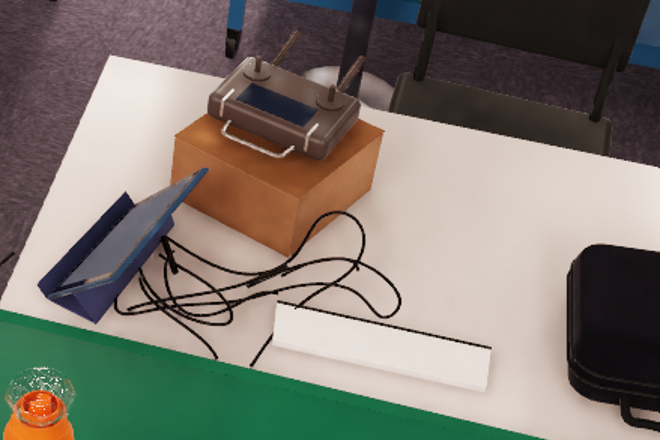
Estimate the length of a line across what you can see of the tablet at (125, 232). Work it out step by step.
True size ~ 9.1 cm
Opposite edges: (103, 214), (152, 253)
Size in the image = sqrt((152 - 103)**2 + (253 - 214)**2) = 63 px
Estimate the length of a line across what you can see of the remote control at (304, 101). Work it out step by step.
True size ~ 18.8 cm
Opposite edges: (231, 73), (356, 121)
Size in the image = sqrt((356 - 231)**2 + (121 - 73)**2) = 134 px
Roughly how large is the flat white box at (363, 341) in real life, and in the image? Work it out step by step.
True size ~ 27.9 cm
Opposite edges: (273, 322), (488, 369)
Size in the image = sqrt((488 - 273)**2 + (369 - 322)**2) = 220 px
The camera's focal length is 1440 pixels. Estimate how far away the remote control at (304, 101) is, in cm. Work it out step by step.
Depth = focal length * true size / size in the image = 1440 * 18.8 / 134 = 202.0 cm
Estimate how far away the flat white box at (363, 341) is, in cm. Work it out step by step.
Depth = focal length * true size / size in the image = 1440 * 27.9 / 220 = 182.6 cm
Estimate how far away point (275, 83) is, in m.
2.015
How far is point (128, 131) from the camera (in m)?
2.155
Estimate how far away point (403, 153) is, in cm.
217.1
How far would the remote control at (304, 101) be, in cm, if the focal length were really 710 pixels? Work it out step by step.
Depth = focal length * true size / size in the image = 710 * 18.8 / 134 = 99.6 cm
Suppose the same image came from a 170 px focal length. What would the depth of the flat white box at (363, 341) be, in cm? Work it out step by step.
Depth = focal length * true size / size in the image = 170 * 27.9 / 220 = 21.6 cm
